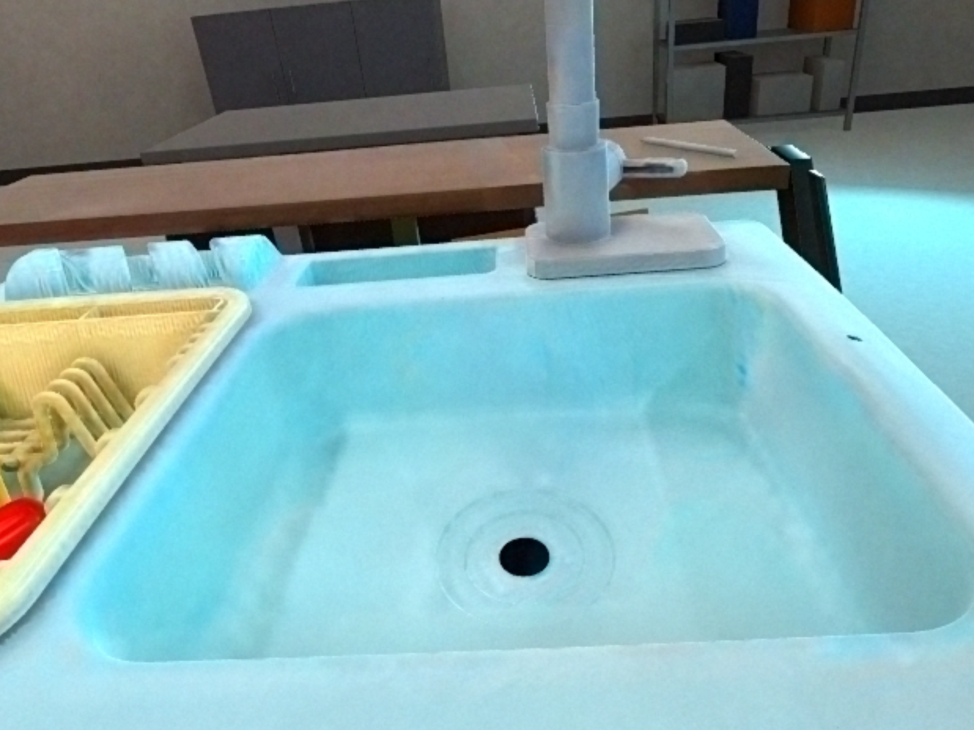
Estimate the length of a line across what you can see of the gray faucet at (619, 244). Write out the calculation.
Real size ~ 8.5 cm
Opposite edges: (525, 252), (723, 237)
Size in the image = sqrt((723 - 525)**2 + (252 - 237)**2) = 199 px
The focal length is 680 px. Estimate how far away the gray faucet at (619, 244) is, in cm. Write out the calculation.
Depth = focal length * real size / size in the image = 680 * 8.5 / 199 = 29.0 cm
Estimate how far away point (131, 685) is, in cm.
13.4
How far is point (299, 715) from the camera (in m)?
0.125
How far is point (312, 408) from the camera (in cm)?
30.0
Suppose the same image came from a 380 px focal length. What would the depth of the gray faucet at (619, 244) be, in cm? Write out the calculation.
Depth = focal length * real size / size in the image = 380 * 8.5 / 199 = 16.2 cm
